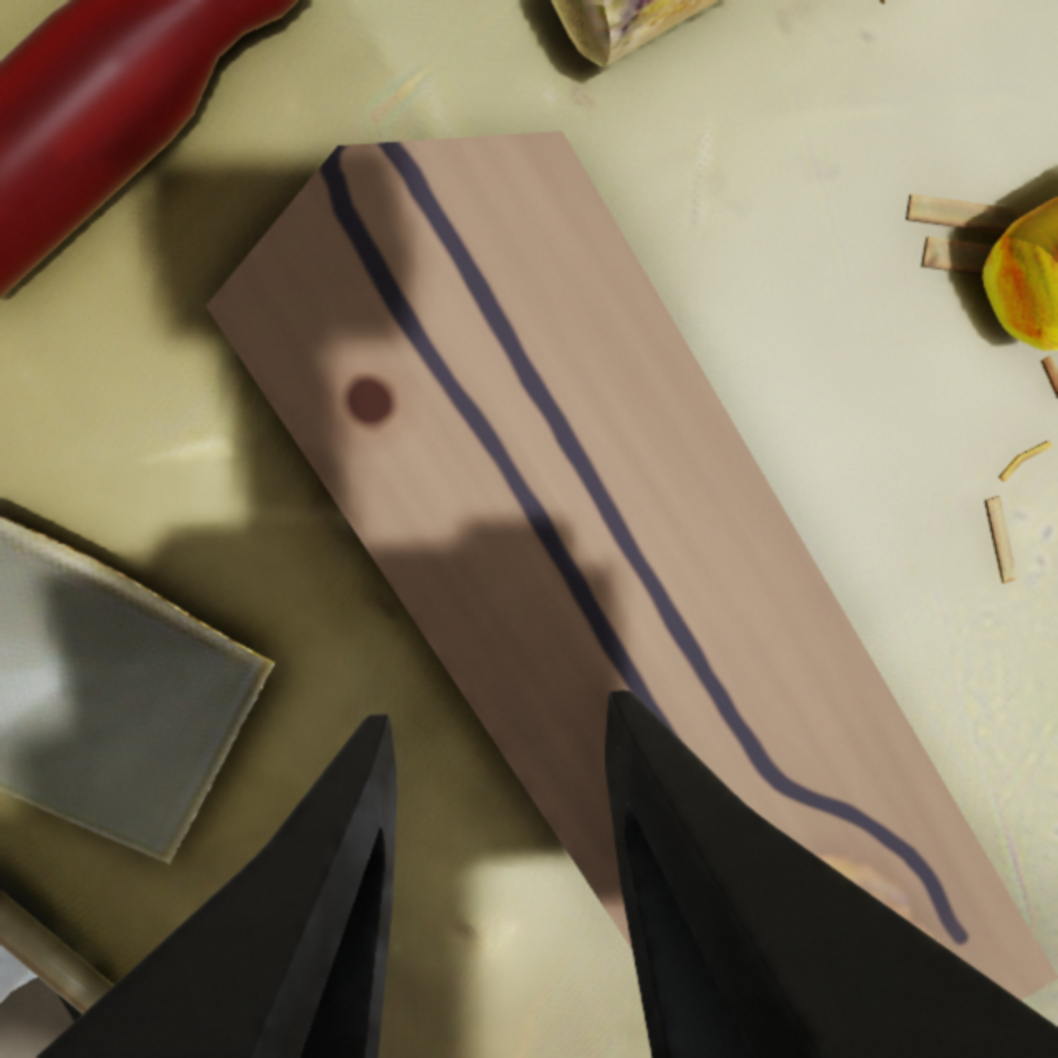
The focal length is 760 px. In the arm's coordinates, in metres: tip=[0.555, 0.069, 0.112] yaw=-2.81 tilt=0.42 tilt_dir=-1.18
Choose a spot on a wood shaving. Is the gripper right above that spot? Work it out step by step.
Wood shaving: at (1007, 561)
Going straight down, the gripper lands at: (499, 658)
Error right in the image ≈ 0.111 m
Error up in the image ≈ 0.013 m
Image right, in the arm's axes = (cos(yaw), sin(yaw)) = (cos(-2.81), sin(-2.81)) = (-0.946, -0.326)
Image up, in the arm's axes = (-sin(yaw), cos(yaw)) = (0.326, -0.946)
Move = error right × image right + error up × image up = 0.111 × (-0.946, -0.326) + 0.013 × (0.326, -0.946) = (-0.101, -0.048) m
Target = tip + move = (0.555, 0.069) + (-0.101, -0.048) = (0.454, 0.021) m
Distance to move = √((-0.101)² + (-0.048)²) = 0.112 m
Lined up (within 0.02 m)? 0.112 ≥ 0.02, so no
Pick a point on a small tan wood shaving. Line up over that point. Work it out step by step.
Small tan wood shaving: at (941, 252)
Going straight down, the gripper lands at: (499, 658)
Error right in the image ≈ 0.094 m
Error up in the image ≈ 0.080 m
Image right, in the arm's axes = (cos(yaw), sin(yaw)) = (cos(-2.81), sin(-2.81)) = (-0.946, -0.326)
Image up, in the arm's axes = (-sin(yaw), cos(yaw)) = (0.326, -0.946)
Move = error right × image right + error up × image up = 0.094 × (-0.946, -0.326) + 0.080 × (0.326, -0.946) = (-0.063, -0.106) m
Target = tip + move = (0.555, 0.069) + (-0.063, -0.106) = (0.492, -0.037) m
Distance to move = √((-0.063)² + (-0.106)²) = 0.123 m
Lined up already (within 0.02 m)? 0.123 ≥ 0.02, so no
